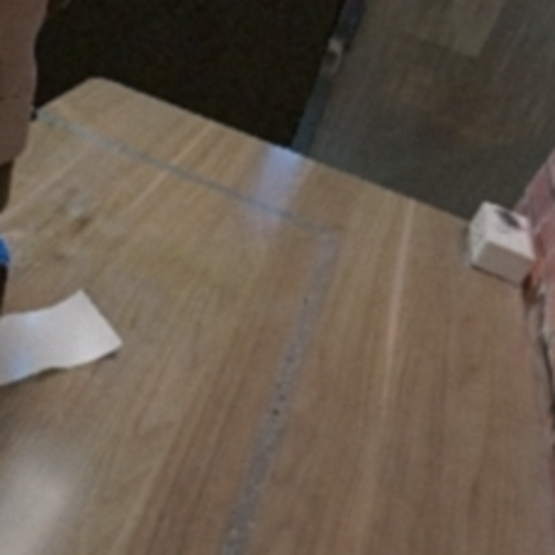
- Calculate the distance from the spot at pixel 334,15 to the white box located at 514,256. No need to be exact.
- 137 centimetres
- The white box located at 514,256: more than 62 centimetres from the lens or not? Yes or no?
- yes
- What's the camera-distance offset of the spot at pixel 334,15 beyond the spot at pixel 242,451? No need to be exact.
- 155 centimetres
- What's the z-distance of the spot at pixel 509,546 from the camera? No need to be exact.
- 62 centimetres
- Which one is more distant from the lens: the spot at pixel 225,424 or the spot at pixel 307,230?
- the spot at pixel 307,230
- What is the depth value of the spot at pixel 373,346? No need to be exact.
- 79 centimetres
